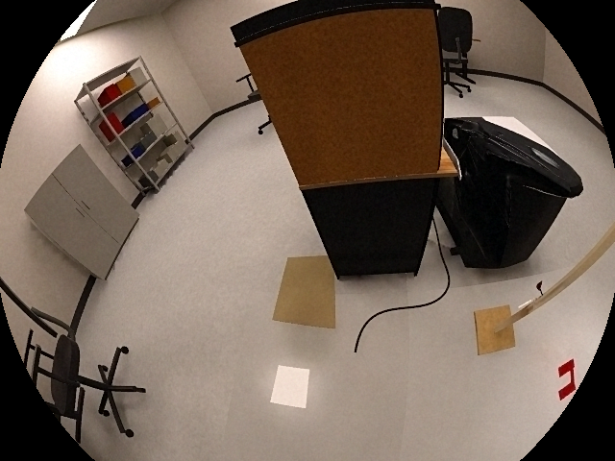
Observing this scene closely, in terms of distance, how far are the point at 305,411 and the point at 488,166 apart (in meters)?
1.022

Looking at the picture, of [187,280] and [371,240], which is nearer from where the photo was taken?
[371,240]

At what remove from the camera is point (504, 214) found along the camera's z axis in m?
0.434

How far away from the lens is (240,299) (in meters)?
1.009

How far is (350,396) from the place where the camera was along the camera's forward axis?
1.999 feet

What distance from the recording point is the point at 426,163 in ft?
1.366

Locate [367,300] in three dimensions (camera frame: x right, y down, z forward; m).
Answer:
(0.246, 0.285, 0.831)

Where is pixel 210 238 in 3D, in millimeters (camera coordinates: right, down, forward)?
(-658, 56, 1372)

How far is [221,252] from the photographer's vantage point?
49.55 inches

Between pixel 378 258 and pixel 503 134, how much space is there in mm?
623

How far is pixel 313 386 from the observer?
2.190ft

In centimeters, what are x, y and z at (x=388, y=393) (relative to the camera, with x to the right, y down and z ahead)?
(28.7, 57.7, 57.5)

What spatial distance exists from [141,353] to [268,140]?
7.127 ft

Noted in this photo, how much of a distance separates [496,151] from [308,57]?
1.692 feet

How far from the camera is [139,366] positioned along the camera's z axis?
868 millimetres

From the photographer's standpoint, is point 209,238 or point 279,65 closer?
point 279,65

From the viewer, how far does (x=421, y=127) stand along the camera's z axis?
0.352 meters

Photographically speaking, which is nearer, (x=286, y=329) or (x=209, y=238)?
(x=286, y=329)

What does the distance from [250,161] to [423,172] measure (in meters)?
1.741

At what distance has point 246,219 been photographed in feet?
4.519

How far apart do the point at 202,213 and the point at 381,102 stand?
5.299 ft

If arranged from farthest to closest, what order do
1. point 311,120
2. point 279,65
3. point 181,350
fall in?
point 181,350
point 311,120
point 279,65

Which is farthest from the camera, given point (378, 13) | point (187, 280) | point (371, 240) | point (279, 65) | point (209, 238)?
point (209, 238)
